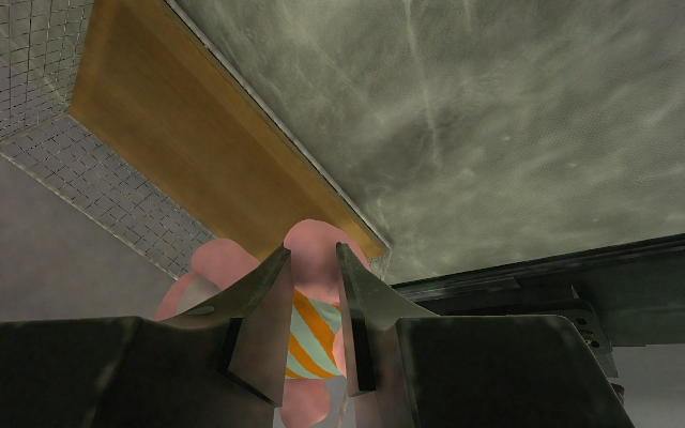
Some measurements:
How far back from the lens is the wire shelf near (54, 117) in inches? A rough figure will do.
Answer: 12 in
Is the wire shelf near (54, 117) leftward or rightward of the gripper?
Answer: left
